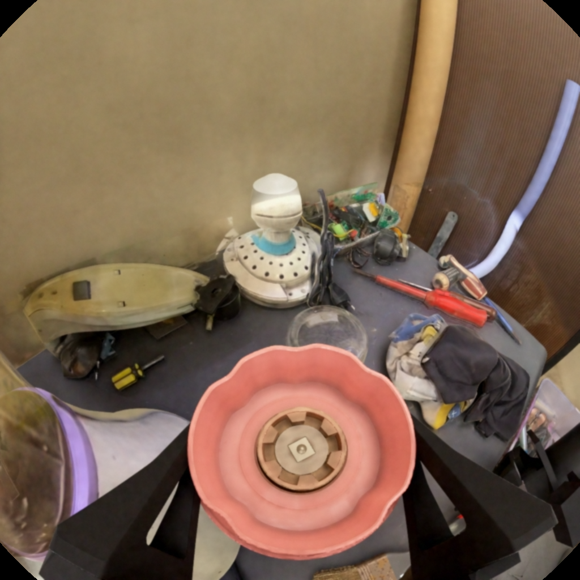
### I'd like the distance from the camera to the dark grey cloth at pixel 470,355. Use a full sentence.
The dark grey cloth at pixel 470,355 sits 9.2 in from the camera.

### Please tell me the depth of the white plastic tube at pixel 484,267 as seen from the camera. Use a full sentence.
The white plastic tube at pixel 484,267 sits 19.1 in from the camera.

### How far does the wooden pole at pixel 416,153 sit from the dark grey cloth at pixel 470,355? Use a full sentence.
A straight line from the dark grey cloth at pixel 470,355 to the wooden pole at pixel 416,153 would be 17.5 in long.

### The white plastic tube at pixel 484,267 from the point at 276,216, distance? Use a full sentence.
The distance of the white plastic tube at pixel 484,267 from the point at 276,216 is about 19.3 in.

